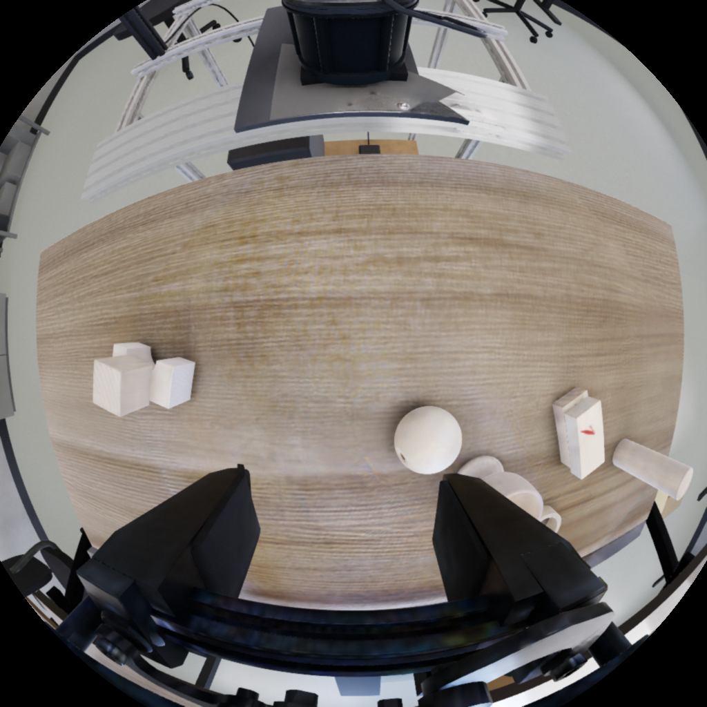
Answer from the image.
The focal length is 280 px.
What is the true 3D distance from the light wooden cylinder at (634,459) to the light wooden cube at (114,374) (metres)?
I get 0.411 metres.
Depth to the light wooden ball at (433,442), please. In metres, please.
0.144 metres, roughly.
Judging by depth only, is the light wooden cylinder at (634,459) nearer to the viewer than the light wooden cube at (114,374)?
No.
Judge whether the flat wooden block at (589,444) lies more than 0.4 metres away from the camera.
No.
Tell me if the point at (319,180) is nearer to the camera than 0.4 metres.
Yes.
So how far away from us is the point at (134,479) in this picture (metres)?
The camera is 0.193 metres from the point at (134,479).
Say the depth of the point at (551,410). In metres, please.
Its depth is about 0.183 metres.
is the point at (482,455) further away than 0.1 metres from cam
Yes.
